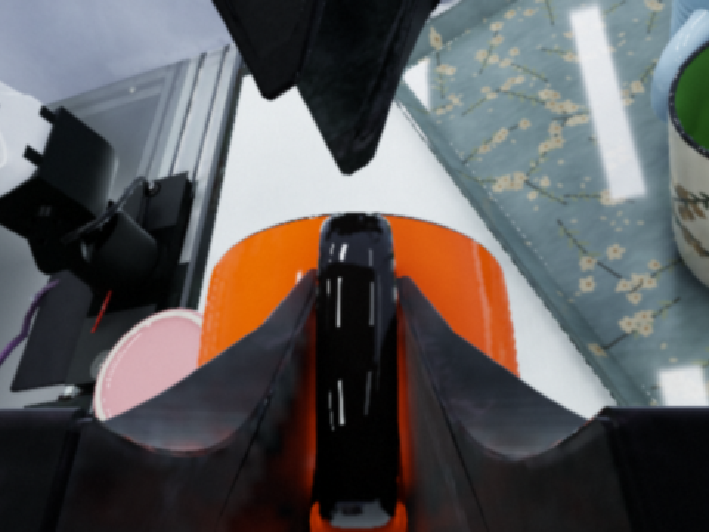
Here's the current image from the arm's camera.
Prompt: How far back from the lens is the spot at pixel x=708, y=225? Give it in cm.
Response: 33.9 centimetres

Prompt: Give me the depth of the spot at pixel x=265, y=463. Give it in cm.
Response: 8.0 centimetres

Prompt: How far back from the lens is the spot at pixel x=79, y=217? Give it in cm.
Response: 47.8 centimetres

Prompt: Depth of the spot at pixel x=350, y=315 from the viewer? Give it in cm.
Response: 11.5 centimetres

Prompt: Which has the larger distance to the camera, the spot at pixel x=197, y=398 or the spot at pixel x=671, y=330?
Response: The spot at pixel x=671, y=330

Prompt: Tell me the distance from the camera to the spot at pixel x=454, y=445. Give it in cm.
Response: 7.2 centimetres

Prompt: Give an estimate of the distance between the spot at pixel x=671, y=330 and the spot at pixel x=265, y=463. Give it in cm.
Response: 36.1 centimetres

